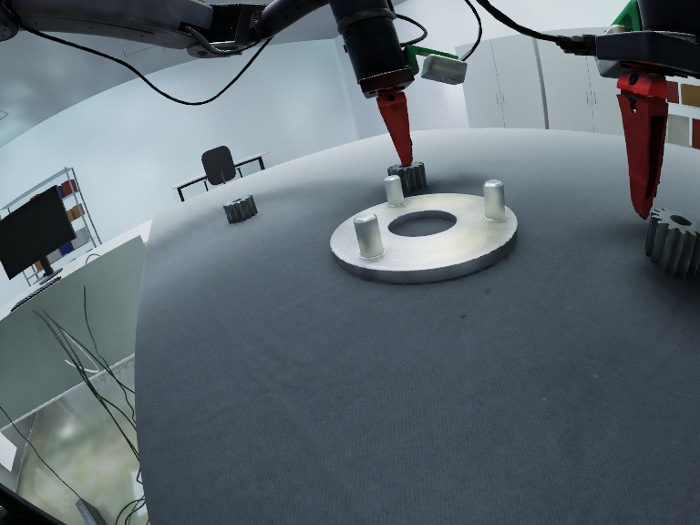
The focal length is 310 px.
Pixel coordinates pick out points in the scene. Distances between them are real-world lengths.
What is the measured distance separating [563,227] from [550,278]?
0.070 m

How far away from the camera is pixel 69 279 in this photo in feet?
2.546

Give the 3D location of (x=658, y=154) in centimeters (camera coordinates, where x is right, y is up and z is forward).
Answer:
(14.6, 5.1, 8.5)

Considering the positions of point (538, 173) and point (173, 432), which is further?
point (538, 173)

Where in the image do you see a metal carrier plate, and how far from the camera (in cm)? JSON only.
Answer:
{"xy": [422, 259], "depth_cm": 16.8}

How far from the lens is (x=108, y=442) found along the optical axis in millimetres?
1026

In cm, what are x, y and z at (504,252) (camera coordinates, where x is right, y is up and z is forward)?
(9.1, 0.6, 16.5)

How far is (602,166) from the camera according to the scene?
285mm

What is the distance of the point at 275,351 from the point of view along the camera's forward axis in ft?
0.453

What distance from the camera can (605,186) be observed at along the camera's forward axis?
226 millimetres

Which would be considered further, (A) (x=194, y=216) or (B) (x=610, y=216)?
(A) (x=194, y=216)

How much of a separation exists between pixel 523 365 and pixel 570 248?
102 mm

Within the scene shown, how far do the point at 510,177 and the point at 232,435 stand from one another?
34.3 centimetres

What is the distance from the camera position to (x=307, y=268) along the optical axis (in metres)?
0.209

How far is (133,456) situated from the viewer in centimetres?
96.2

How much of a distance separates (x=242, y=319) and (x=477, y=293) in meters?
0.129

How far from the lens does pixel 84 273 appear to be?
812mm

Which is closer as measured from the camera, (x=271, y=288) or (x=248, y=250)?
(x=271, y=288)

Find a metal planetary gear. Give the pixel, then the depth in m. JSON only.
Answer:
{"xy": [236, 207], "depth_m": 0.368}
